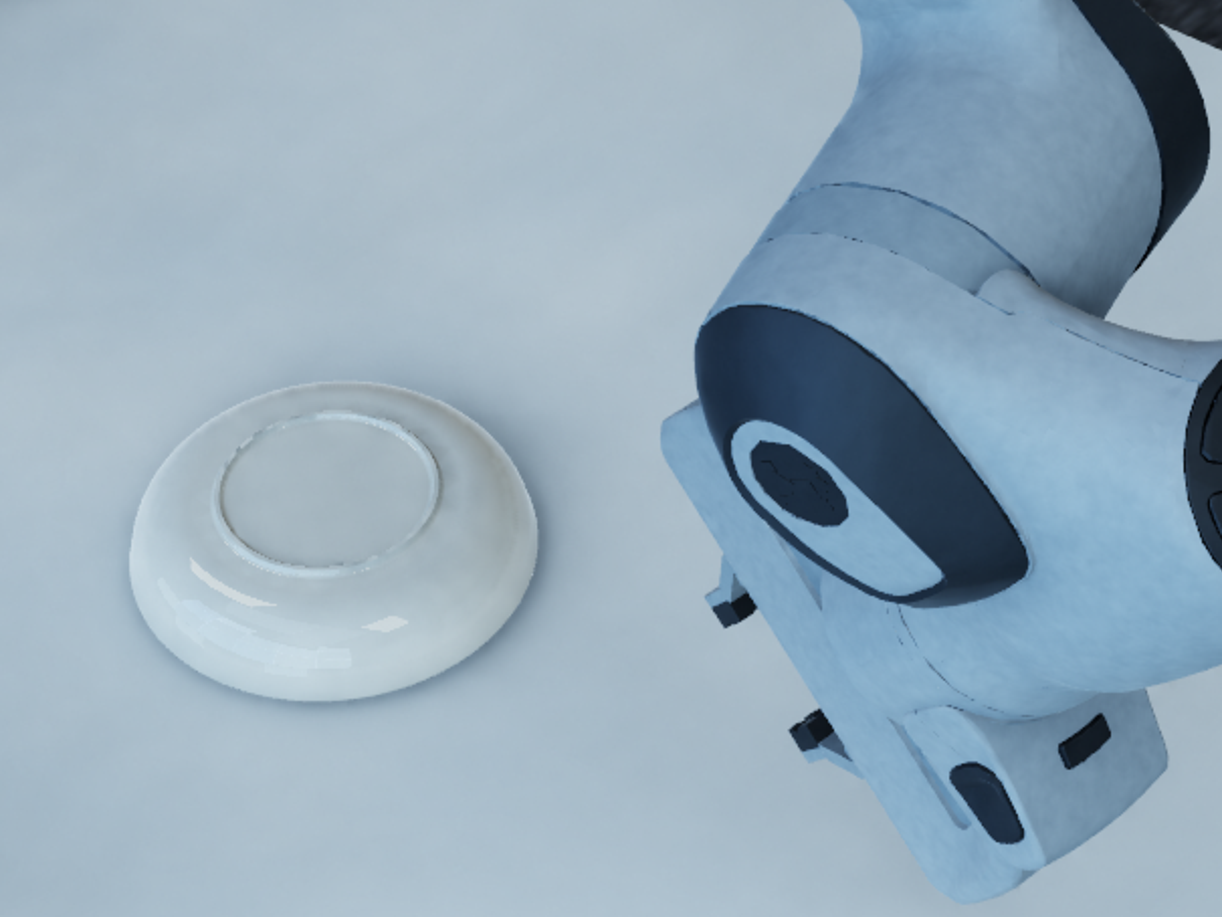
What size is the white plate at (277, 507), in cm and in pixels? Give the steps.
Actual size ≈ 17.5 cm
Edge pixels: (131, 541), (537, 541)
Size in pixels = 537 − 131 = 406 px
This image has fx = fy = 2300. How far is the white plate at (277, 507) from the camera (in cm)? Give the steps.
Distance = focal length × actual size / size in pixels = 2300 × 17.5 / 406 = 99.1 cm
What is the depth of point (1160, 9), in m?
2.556
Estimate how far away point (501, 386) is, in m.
1.084
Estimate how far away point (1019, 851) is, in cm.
73.3
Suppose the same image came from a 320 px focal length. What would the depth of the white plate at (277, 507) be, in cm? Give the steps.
Distance = focal length × actual size / size in pixels = 320 × 17.5 / 406 = 13.8 cm
